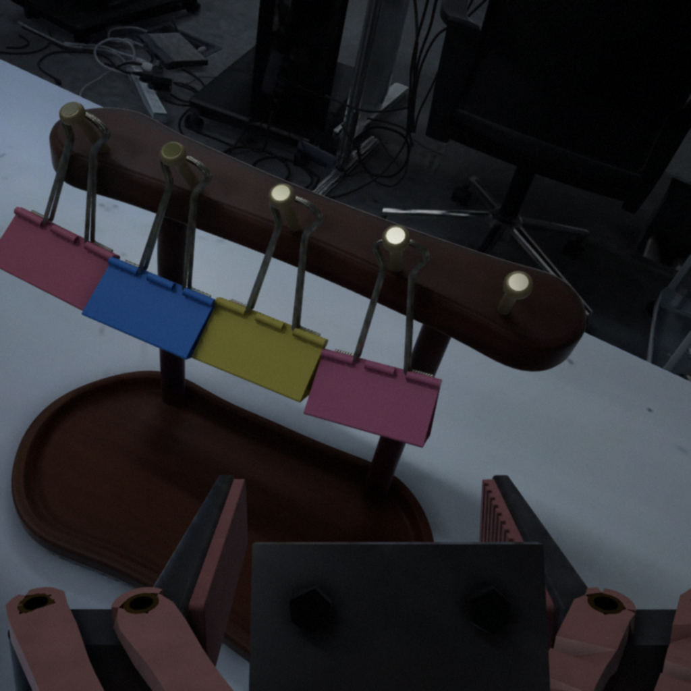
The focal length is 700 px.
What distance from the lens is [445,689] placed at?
6.3cm

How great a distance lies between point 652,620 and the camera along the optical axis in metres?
0.125

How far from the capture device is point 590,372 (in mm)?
533

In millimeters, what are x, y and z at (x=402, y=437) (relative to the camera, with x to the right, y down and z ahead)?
(22, 36, 277)

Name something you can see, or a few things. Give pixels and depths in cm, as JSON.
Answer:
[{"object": "pink binder clip", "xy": [349, 387], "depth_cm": 28.5}, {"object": "yellow binder clip", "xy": [246, 332], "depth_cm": 29.4}, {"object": "blue binder clip", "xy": [158, 318], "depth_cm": 29.5}]

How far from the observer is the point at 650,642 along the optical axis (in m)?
0.120

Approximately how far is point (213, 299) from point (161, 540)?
146 millimetres

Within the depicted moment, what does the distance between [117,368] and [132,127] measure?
0.587 ft

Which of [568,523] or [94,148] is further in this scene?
[568,523]

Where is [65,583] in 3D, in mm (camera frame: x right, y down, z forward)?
(-138, 117, 346)

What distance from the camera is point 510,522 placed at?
0.534 feet

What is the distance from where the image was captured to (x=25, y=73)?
689 millimetres

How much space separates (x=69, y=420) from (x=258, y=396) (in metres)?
0.115

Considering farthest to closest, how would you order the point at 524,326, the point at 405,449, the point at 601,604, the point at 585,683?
the point at 405,449 > the point at 524,326 > the point at 601,604 > the point at 585,683

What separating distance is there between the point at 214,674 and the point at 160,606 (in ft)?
0.068

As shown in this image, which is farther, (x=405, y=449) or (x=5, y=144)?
(x=5, y=144)

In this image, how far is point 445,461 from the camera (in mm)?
445

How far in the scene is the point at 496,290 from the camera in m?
0.284
